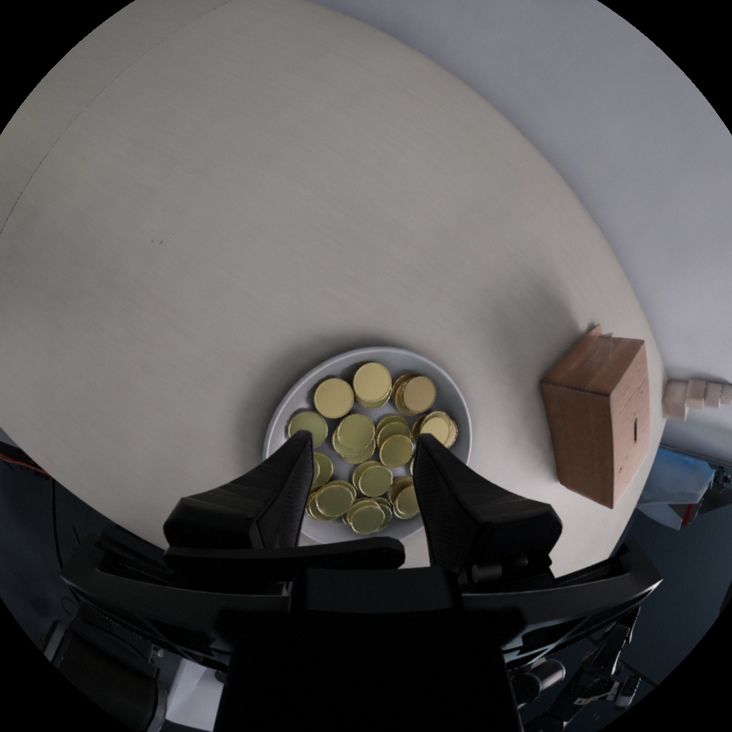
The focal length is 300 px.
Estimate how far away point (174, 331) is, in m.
0.207
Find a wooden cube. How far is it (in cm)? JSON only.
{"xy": [674, 389], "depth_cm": 50.5}
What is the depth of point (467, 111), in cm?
27.1
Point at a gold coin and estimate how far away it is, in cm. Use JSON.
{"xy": [374, 388], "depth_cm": 25.3}
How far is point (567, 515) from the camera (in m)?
0.399
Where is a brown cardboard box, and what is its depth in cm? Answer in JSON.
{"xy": [597, 445], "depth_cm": 27.0}
